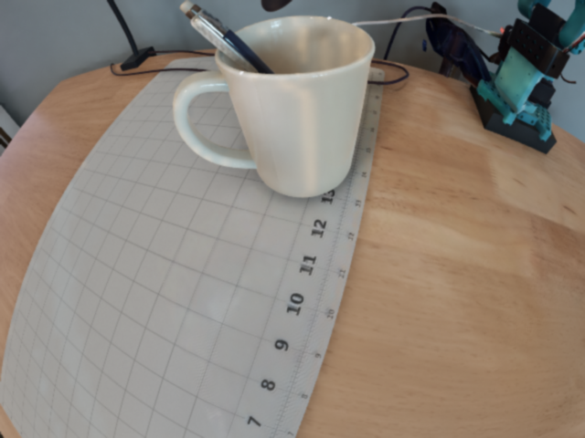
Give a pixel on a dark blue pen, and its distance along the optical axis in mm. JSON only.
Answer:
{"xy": [195, 14], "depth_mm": 83}

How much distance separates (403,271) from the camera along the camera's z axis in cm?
14.8

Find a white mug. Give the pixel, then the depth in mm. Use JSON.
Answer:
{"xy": [299, 103], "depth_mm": 98}

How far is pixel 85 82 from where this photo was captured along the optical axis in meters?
0.35

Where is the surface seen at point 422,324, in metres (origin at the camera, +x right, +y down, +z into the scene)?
(0.079, 0.064, 0.132)

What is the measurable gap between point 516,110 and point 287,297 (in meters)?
0.26

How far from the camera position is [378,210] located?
169mm

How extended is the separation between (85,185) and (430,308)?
1.063ft

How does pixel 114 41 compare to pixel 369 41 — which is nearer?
pixel 369 41

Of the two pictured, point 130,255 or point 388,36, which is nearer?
point 130,255

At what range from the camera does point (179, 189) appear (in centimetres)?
18.8

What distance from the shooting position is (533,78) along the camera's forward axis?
120 millimetres

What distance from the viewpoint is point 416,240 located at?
0.16 m

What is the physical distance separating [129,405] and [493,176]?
337 mm

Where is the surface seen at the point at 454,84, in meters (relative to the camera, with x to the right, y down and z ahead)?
(0.200, -0.166, 0.239)

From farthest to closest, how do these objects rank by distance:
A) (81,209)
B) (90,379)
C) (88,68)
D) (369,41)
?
(88,68) → (81,209) → (90,379) → (369,41)

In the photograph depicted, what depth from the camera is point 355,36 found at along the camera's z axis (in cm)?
11.0

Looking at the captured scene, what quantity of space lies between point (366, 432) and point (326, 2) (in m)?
0.50

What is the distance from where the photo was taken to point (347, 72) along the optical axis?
0.289ft
